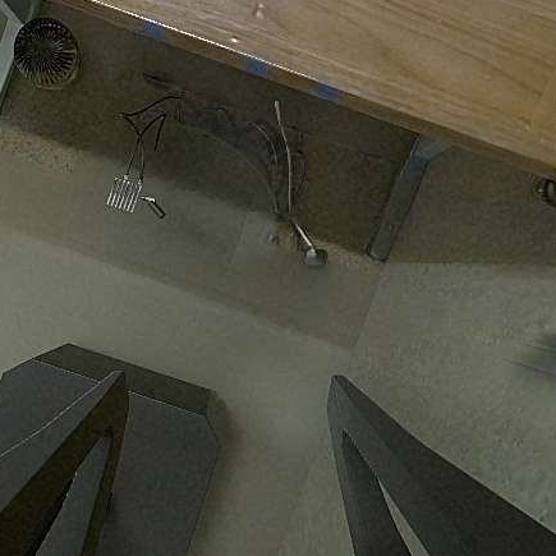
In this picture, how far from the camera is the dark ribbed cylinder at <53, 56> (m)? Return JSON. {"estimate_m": 1.004}
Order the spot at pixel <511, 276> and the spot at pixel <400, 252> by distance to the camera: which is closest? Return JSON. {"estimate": "spot at pixel <511, 276>"}
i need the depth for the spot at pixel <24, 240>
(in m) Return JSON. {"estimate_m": 1.068}
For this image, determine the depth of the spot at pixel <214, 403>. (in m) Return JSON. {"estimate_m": 1.083}
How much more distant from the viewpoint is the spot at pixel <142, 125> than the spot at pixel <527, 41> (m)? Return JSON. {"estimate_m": 0.779}
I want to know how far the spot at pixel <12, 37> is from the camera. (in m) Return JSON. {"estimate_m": 1.017}
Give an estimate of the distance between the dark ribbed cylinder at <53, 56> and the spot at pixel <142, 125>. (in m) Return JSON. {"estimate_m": 0.339}
